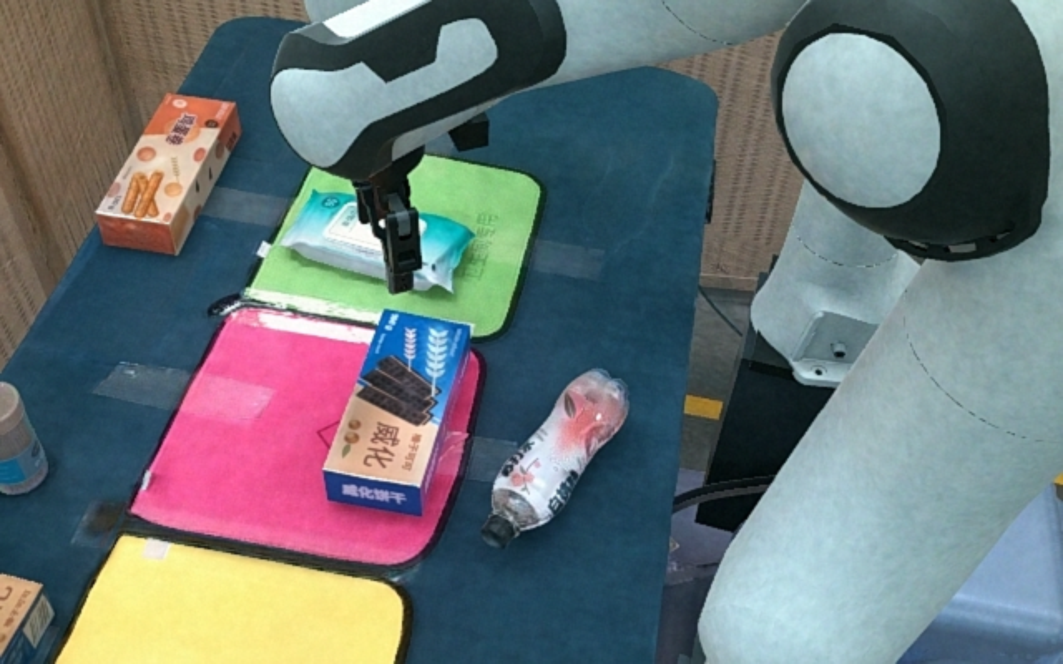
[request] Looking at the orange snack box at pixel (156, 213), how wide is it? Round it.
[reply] I'd estimate 10 centimetres.
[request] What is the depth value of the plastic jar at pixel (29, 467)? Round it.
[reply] Its depth is about 105 centimetres.
